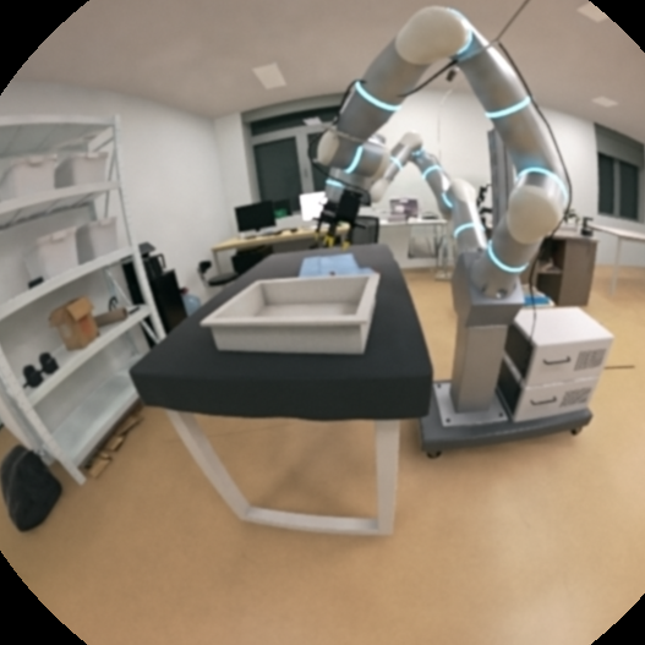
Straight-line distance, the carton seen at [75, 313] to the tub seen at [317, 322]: 153.3 centimeters.
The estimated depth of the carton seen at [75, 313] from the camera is 115.2 centimeters.
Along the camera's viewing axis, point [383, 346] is 52.2 centimeters out.
